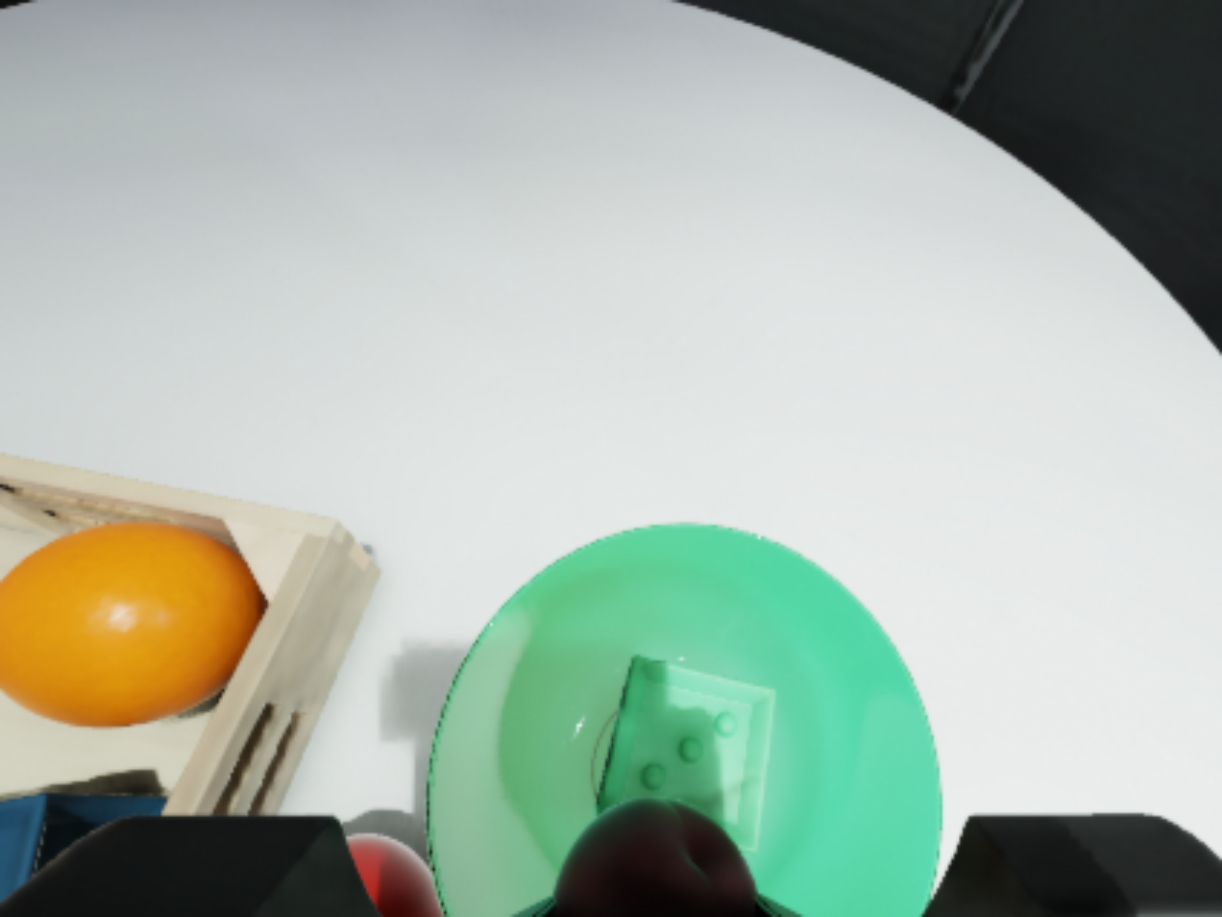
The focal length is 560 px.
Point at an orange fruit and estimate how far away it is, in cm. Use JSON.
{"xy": [171, 624], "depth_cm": 17.6}
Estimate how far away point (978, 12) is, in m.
0.695
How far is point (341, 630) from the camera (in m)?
0.229
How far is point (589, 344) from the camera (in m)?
0.338
